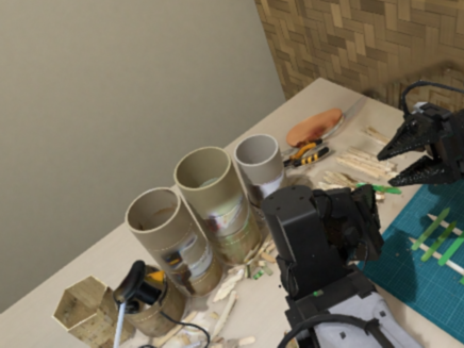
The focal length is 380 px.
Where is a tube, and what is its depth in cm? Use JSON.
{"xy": [176, 252], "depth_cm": 58.7}
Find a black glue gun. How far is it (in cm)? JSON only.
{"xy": [134, 284], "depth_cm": 60.2}
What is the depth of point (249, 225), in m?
0.68
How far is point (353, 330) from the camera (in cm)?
27.8
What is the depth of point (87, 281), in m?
0.63
